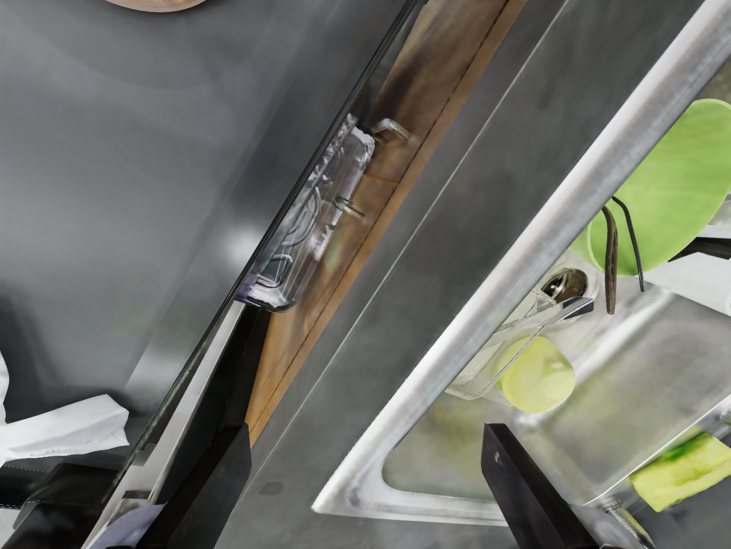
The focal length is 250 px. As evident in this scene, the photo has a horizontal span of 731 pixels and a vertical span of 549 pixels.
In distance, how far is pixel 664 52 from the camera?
117 millimetres

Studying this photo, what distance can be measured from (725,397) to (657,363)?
6.1 cm

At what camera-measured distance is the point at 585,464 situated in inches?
14.40

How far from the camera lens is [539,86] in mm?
113

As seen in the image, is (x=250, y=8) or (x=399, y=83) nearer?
(x=250, y=8)

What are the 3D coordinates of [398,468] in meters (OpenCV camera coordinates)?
(0.033, 0.195, 0.254)

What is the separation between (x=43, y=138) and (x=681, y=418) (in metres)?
0.62

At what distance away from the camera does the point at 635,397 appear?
1.152 ft

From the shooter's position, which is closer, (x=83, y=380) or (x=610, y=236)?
(x=83, y=380)

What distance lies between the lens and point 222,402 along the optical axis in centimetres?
45.4

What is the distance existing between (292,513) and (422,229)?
0.26 meters

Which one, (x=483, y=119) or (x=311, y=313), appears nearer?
(x=483, y=119)

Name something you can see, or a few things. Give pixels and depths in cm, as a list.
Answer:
- knife [569, 305]: 30.7 cm
- white crumpled napkin [28, 441]: 14.9 cm
- yellow sponge [700, 466]: 29.8 cm

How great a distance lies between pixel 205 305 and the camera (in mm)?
162

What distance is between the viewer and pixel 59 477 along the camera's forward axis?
0.18m

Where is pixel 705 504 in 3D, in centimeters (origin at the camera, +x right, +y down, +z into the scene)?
(49.0, 33.0, 36.2)

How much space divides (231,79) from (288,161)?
0.04m

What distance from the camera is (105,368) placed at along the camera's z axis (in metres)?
0.17
